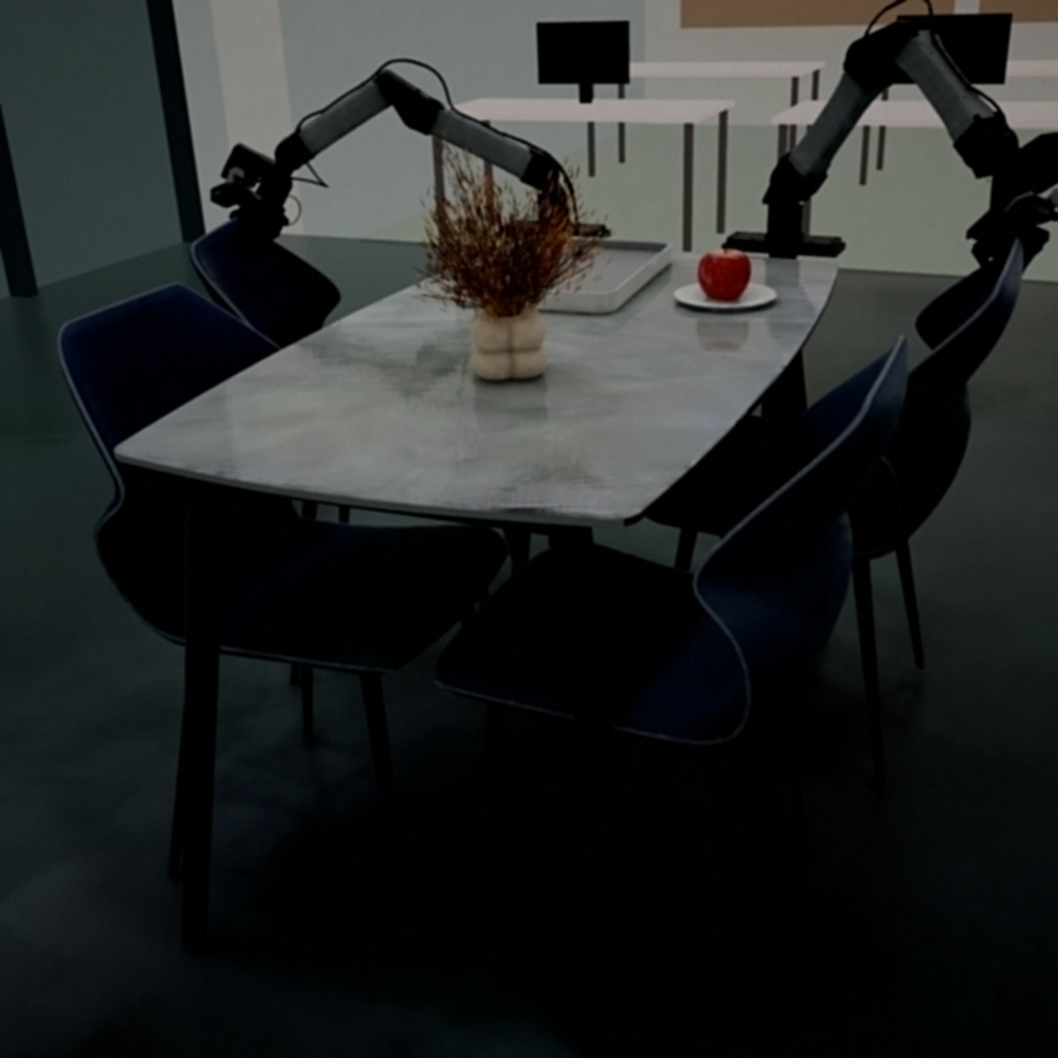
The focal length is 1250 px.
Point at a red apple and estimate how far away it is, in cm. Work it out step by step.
Pixel: (714, 275)
Edges: (697, 274), (751, 274)
Apparent size = 751 - 697 = 54 px
Actual size ≈ 8.1 cm
Depth = focal length × actual size / apparent size = 1250 × 8.1 / 54 = 187.5 cm
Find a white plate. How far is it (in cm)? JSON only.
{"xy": [760, 293], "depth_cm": 195.3}
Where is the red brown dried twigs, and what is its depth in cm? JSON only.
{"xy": [502, 293], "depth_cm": 153.6}
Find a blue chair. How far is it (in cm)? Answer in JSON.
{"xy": [950, 327], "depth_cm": 195.6}
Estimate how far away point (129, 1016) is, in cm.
161.0
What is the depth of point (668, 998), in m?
1.605
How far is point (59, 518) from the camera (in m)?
3.109
